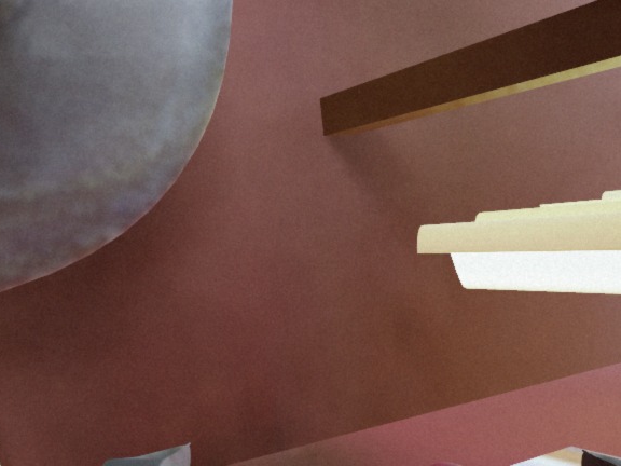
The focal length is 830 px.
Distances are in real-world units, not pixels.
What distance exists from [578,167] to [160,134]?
68.4 cm

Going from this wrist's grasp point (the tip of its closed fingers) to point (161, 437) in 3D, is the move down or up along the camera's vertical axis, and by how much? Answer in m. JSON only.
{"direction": "down", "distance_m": 0.137}

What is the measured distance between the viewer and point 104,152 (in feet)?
1.708

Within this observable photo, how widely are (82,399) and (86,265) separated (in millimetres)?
121

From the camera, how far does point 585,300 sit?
106.3 cm

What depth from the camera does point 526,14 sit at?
3.379 feet

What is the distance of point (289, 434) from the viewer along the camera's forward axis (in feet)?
2.823

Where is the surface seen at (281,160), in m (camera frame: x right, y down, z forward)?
(-0.030, -0.076, 0.865)

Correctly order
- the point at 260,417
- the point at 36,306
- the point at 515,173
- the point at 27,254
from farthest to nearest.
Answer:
the point at 515,173
the point at 260,417
the point at 36,306
the point at 27,254

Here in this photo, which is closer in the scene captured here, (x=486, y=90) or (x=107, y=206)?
(x=107, y=206)

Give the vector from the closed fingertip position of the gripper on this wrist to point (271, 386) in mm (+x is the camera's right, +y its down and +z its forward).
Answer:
(-60, 100, 624)

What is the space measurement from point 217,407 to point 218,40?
1.300 feet

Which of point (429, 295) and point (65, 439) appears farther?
point (429, 295)

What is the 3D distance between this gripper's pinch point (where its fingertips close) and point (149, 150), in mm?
353

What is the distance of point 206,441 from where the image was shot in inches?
32.21

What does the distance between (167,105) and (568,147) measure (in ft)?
2.186

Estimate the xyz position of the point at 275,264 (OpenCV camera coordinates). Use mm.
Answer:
(-36, 33, 859)

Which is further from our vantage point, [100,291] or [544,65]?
[100,291]

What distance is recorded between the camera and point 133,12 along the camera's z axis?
526mm

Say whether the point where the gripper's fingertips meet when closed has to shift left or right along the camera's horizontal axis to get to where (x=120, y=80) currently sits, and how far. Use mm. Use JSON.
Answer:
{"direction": "left", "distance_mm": 138}

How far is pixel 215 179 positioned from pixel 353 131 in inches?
6.04

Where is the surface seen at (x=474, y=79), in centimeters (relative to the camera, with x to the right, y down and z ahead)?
(13.2, -12.3, 66.4)

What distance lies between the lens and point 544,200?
1035 millimetres

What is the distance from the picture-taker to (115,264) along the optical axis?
30.79 inches

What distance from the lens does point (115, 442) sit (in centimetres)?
77.7

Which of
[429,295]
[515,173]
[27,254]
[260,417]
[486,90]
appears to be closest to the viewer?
[27,254]

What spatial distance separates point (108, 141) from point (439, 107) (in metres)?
0.320
